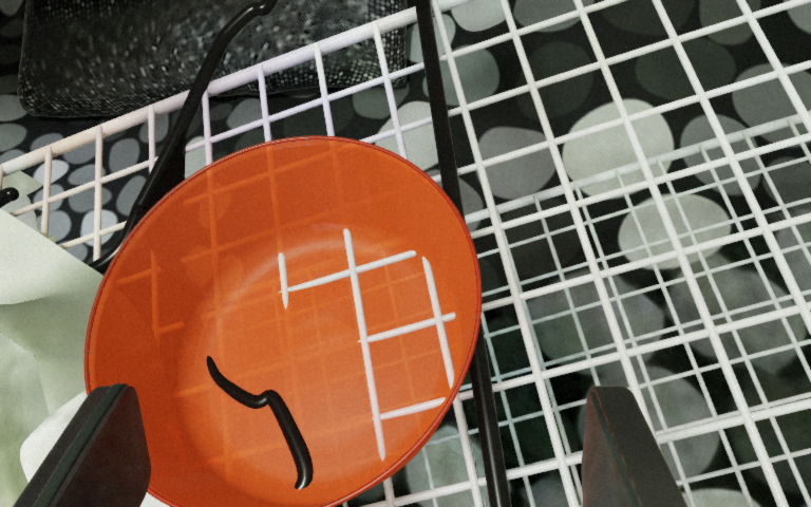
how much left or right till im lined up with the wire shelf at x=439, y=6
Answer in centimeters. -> 2.1cm right.
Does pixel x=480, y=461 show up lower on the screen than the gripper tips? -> Yes.
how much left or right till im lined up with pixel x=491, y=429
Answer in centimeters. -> 3.3cm right.
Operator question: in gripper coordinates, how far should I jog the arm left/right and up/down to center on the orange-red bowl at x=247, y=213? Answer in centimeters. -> 4.9cm left, 1.6cm down.
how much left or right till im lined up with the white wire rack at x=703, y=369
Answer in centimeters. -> 17.3cm right.
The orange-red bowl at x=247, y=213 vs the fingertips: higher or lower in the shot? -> Higher.
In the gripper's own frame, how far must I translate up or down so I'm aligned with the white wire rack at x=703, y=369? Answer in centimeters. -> 14.7cm down.
